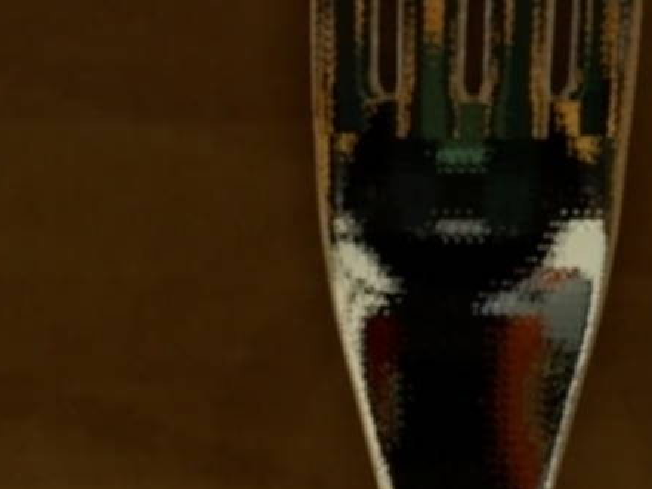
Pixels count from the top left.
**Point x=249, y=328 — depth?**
About 15.4 cm

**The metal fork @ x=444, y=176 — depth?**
About 11.3 cm

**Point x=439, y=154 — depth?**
About 11.2 cm

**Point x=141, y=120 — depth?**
About 14.6 cm

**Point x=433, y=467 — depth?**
About 11.7 cm

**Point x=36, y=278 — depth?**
About 15.3 cm

